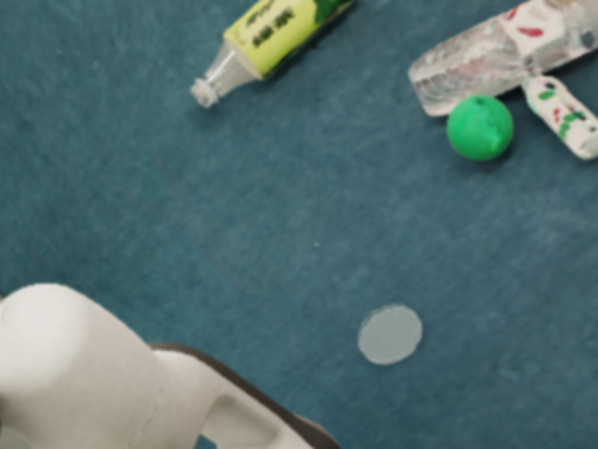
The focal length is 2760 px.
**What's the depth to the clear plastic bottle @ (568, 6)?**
2.66 metres

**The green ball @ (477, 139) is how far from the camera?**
2.64 metres

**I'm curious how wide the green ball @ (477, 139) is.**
0.06 metres

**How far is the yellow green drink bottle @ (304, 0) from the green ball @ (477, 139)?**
0.28 metres

